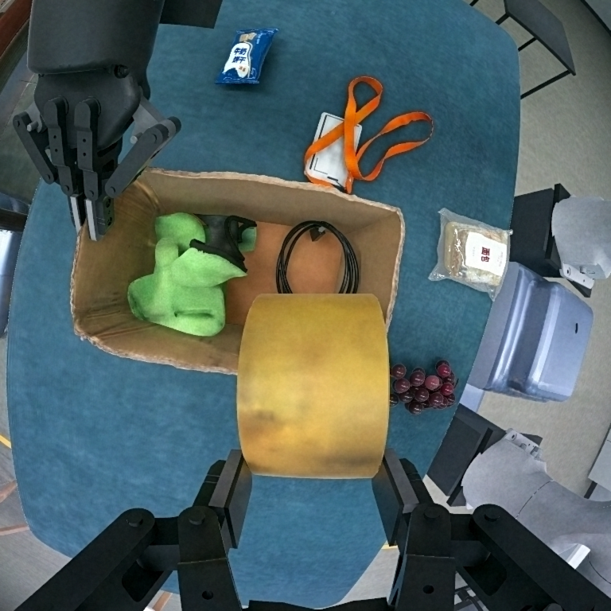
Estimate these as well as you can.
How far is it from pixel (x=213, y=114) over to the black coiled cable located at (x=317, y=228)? About 20.9 cm.
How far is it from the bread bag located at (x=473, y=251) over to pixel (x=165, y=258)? About 35.5 cm.
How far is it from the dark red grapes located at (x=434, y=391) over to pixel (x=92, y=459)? About 50.9 cm.
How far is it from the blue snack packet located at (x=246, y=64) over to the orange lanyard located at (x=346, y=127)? About 15.5 cm.
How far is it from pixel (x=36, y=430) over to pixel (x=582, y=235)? About 96.9 cm.
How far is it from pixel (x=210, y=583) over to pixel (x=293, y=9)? About 59.5 cm.
